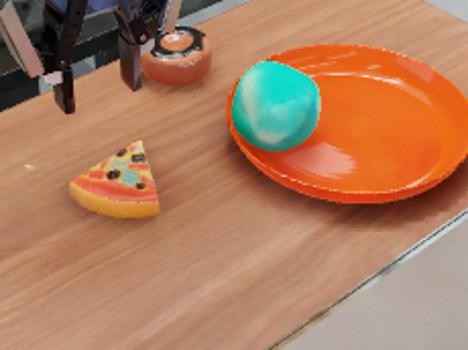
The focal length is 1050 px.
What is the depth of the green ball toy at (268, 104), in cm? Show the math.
Actual span: about 6.3 cm
Edge pixels: (234, 93), (317, 121)
Apparent span = sqrt((317 - 234)^2 + (121 - 93)^2) = 88 px
Depth = focal length * actual span / apparent span = 1050 * 6.3 / 88 = 75.2 cm
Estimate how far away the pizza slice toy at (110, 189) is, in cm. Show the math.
Actual span: about 5.6 cm
Edge pixels: (77, 201), (152, 176)
Apparent span = sqrt((152 - 77)^2 + (201 - 176)^2) = 79 px
Depth = focal length * actual span / apparent span = 1050 * 5.6 / 79 = 74.4 cm
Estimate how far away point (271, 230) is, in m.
0.716
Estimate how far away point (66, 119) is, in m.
0.829
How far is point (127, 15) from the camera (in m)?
0.681
